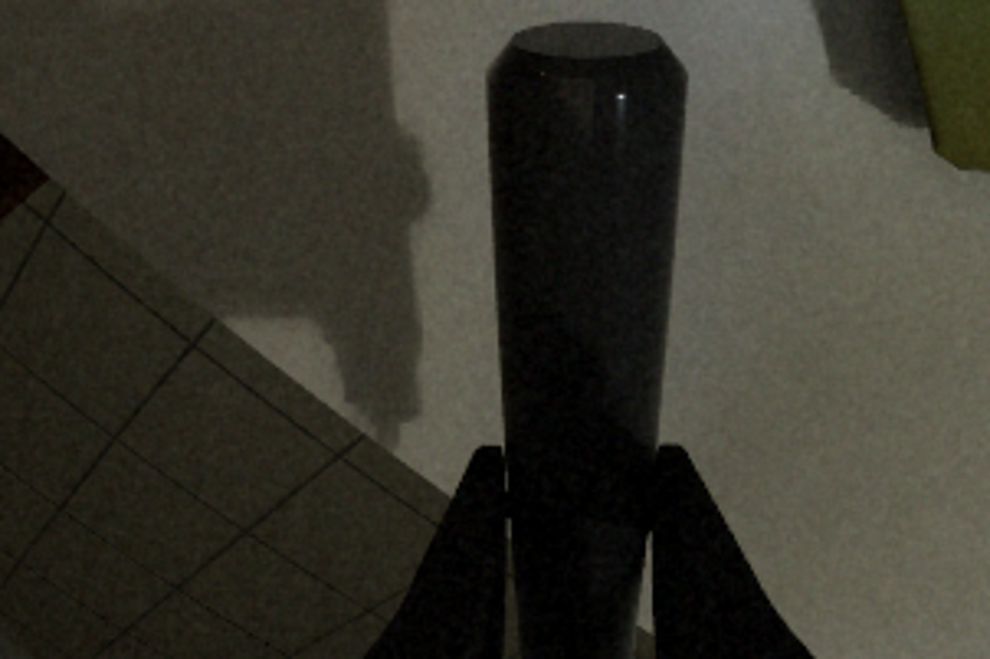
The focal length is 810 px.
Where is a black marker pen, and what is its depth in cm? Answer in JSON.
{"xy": [581, 201], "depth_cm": 7.1}
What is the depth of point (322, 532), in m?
1.685
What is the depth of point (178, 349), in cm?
141.0
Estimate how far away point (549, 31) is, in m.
0.074
